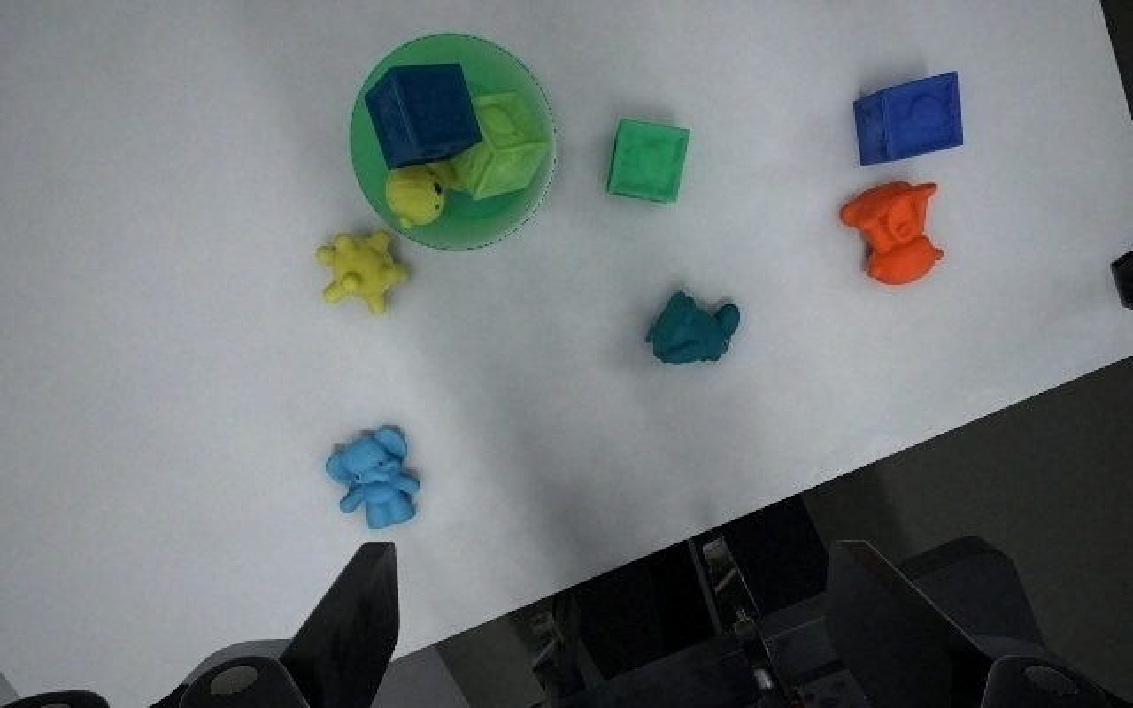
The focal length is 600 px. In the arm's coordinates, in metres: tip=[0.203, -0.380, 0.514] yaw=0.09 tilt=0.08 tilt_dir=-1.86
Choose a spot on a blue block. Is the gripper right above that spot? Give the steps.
Blue block: pixel (413, 108)
Where the gripper would land: (589, 298)
Offset right in the picture ≈ -0.120 m
Offset up in the picture ≈ 0.142 m
Picture right, in the arm's axes = (cos(yaw), sin(yaw)) = (cos(0.09), sin(0.09)) = (0.996, 0.090)
Picture up, in the arm's axes = (-sin(yaw), cos(yaw)) = (-0.090, 0.996)
Move = offset right · picture right + offset up · picture up = -0.120 · (0.996, 0.090) + 0.142 · (-0.090, 0.996) = (-0.132, 0.131) m
Target = tip + move = (0.203, -0.380) + (-0.132, 0.131) = (0.071, -0.249) m
Distance to move = √((-0.132)² + 0.131²) = 0.186 m
Lined up (within 0.02 m)? 0.186 ≥ 0.02, so no
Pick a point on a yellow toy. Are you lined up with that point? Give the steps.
Yellow toy: pixel (406, 199)
Where the gripper would land: (589, 298)
Offset right in the picture ≈ -0.137 m
Offset up in the picture ≈ 0.086 m
Picture right, in the arm's axes = (cos(yaw), sin(yaw)) = (cos(0.09), sin(0.09)) = (0.996, 0.090)
Picture up, in the arm's axes = (-sin(yaw), cos(yaw)) = (-0.090, 0.996)
Move = offset right · picture right + offset up · picture up = -0.137 · (0.996, 0.090) + 0.086 · (-0.090, 0.996) = (-0.144, 0.073) m
Target = tip + move = (0.203, -0.380) + (-0.144, 0.073) = (0.059, -0.307) m
Distance to move = √((-0.144)² + 0.073²) = 0.161 m
Lined up (within 0.02 m)? 0.161 ≥ 0.02, so no
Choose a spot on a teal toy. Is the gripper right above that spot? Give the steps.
Teal toy: pixel (685, 338)
Where the gripper would land: (589, 298)
Offset right in the picture ≈ 0.079 m
Offset up in the picture ≈ -0.026 m
Picture right, in the arm's axes = (cos(yaw), sin(yaw)) = (cos(0.09), sin(0.09)) = (0.996, 0.090)
Picture up, in the arm's axes = (-sin(yaw), cos(yaw)) = (-0.090, 0.996)
Move = offset right · picture right + offset up · picture up = 0.079 · (0.996, 0.090) + (-0.026) · (-0.090, 0.996) = (0.081, -0.019) m
Target = tip + move = (0.203, -0.380) + (0.081, -0.019) = (0.284, -0.399) m
Distance to move = √(0.081² + (-0.019)²) = 0.083 m
Lined up (within 0.02 m)? 0.083 ≥ 0.02, so no
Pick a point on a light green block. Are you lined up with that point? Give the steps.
Light green block: pixel (484, 169)
Where the gripper would land: (589, 298)
Offset right in the picture ≈ -0.080 m
Offset up in the picture ≈ 0.107 m
Picture right, in the arm's axes = (cos(yaw), sin(yaw)) = (cos(0.09), sin(0.09)) = (0.996, 0.090)
Picture up, in the arm's axes = (-sin(yaw), cos(yaw)) = (-0.090, 0.996)
Move = offset right · picture right + offset up · picture up = -0.080 · (0.996, 0.090) + 0.107 · (-0.090, 0.996) = (-0.089, 0.099) m
Target = tip + move = (0.203, -0.380) + (-0.089, 0.099) = (0.114, -0.281) m
Distance to move = √((-0.089)² + 0.099²) = 0.133 m
Lined up (within 0.02 m)? 0.133 ≥ 0.02, so no
